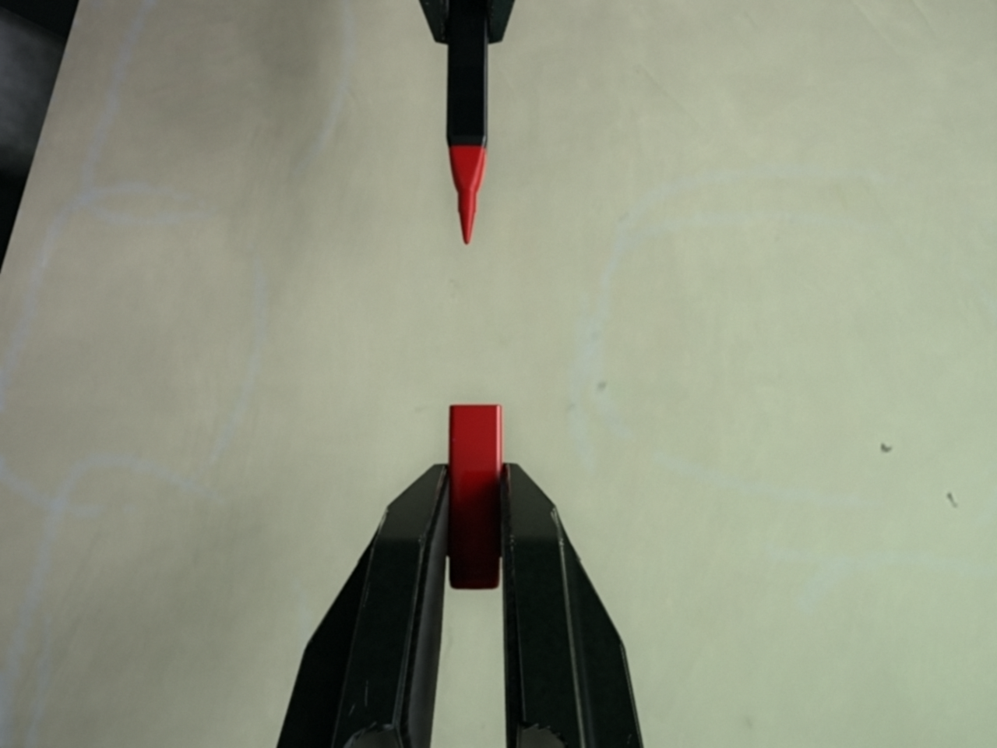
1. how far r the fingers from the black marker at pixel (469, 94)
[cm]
9 cm
